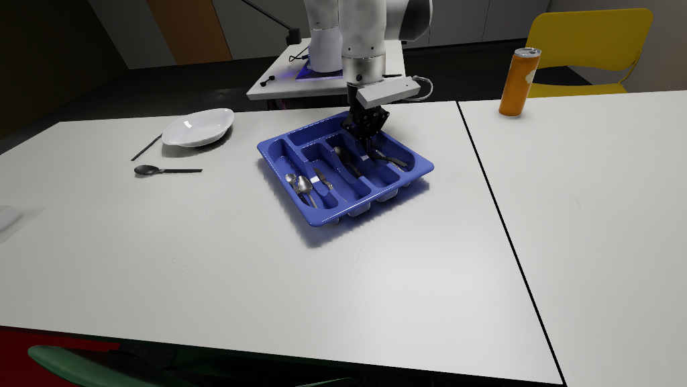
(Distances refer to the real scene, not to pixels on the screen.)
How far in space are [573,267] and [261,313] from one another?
0.474 m

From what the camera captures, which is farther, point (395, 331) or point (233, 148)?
point (233, 148)

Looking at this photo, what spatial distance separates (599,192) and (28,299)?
1.045m

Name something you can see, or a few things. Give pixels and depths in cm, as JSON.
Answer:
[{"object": "white dish", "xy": [198, 123], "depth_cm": 91.7}, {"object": "black handled spoon", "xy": [149, 168], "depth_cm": 75.9}, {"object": "orange can", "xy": [519, 72], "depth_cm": 67.6}]

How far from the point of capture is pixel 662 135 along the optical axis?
0.620m

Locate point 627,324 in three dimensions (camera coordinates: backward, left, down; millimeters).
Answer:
(-354, -360, 166)

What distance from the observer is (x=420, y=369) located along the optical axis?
13.47 inches

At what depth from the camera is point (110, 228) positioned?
60.3 cm

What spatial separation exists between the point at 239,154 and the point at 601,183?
0.819 meters

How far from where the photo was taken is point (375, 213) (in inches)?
21.43

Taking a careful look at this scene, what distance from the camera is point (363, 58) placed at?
0.520 m

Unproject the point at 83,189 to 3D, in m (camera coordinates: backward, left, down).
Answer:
(-0.728, 0.678, -0.010)

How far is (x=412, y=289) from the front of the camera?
42.0 centimetres

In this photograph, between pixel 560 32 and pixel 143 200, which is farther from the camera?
pixel 560 32

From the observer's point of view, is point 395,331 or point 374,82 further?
point 374,82

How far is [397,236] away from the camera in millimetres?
498

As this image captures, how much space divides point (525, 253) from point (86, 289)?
74.6 cm

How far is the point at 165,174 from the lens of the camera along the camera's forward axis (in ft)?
2.421
